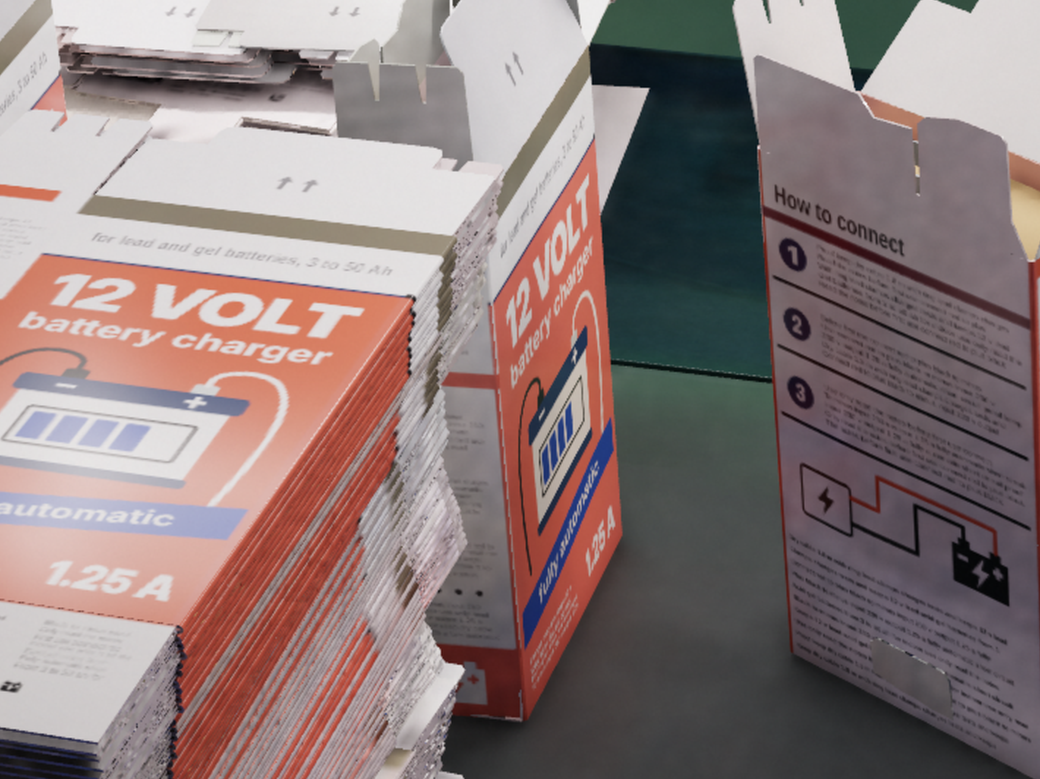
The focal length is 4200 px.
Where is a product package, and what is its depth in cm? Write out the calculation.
Position in the image: (1008, 447)
Edge pixels: (910, 714), (964, 10)
Apparent span = √((964 − 910)² + (714 − 10)²) = 706 px
Real span ≈ 33.1 cm
Distance = focal length × real span / apparent span = 4200 × 33.1 / 706 = 196.9 cm
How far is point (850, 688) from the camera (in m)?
1.984
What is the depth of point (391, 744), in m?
1.786
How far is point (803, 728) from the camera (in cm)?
195.9
